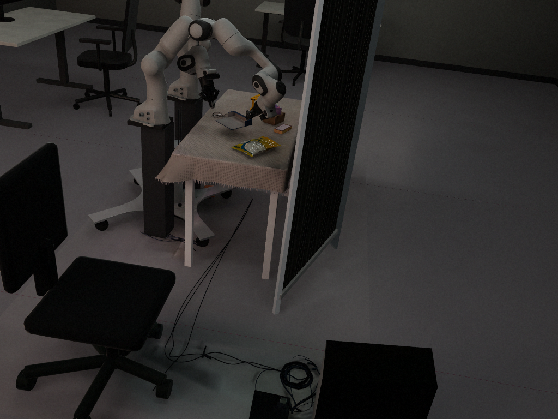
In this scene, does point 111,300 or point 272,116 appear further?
point 272,116

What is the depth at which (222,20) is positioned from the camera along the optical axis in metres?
2.586

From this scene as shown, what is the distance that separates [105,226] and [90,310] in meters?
1.386

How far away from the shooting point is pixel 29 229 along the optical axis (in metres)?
1.836

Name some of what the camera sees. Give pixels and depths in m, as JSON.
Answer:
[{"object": "yellow food bag", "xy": [254, 149], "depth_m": 2.689}, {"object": "open tray", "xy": [235, 120], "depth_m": 2.943}]

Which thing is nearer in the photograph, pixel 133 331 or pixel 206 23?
pixel 133 331

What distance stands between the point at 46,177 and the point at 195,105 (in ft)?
5.134

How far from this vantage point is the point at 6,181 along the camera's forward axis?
166.6 cm

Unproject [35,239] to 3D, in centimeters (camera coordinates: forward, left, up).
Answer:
(188.6, 87.9, -10.9)

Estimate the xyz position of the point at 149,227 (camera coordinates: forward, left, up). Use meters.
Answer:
(3.227, 0.803, -0.113)

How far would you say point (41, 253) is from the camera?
192.2 cm

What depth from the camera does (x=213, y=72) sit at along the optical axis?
2.880 m

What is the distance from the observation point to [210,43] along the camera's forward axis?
127.14 inches

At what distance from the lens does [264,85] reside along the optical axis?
2.625m

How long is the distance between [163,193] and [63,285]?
3.744 ft

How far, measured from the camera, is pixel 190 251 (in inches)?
116.74

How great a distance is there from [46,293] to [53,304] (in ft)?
0.281

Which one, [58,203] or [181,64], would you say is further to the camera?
[181,64]
